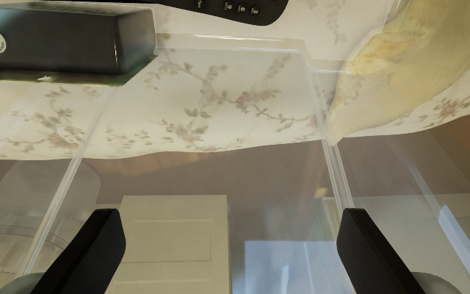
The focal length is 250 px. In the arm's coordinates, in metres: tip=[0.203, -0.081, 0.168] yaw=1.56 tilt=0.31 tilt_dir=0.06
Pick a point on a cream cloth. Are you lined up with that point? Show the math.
Cream cloth: pixel (385, 47)
Spot straight below the gripper: (229, 45)
Offset right in the image ≈ 0.145 m
Offset up in the image ≈ 0.006 m
Image right, in the arm's axes = (cos(yaw), sin(yaw)) = (cos(1.56), sin(1.56)) = (0.011, 1.000)
Image up, in the arm's axes = (-sin(yaw), cos(yaw)) = (-1.000, 0.011)
Move = offset right × image right + offset up × image up = 0.145 × (0.011, 1.000) + 0.006 × (-1.000, 0.011) = (-0.004, 0.145) m
New position = tip + move = (0.203, -0.081) + (-0.004, 0.145) = (0.199, 0.064) m
Distance to move = √((-0.004)² + 0.145²) = 0.145 m
Lined up (within 0.02 m)? 0.145 ≥ 0.02, so no
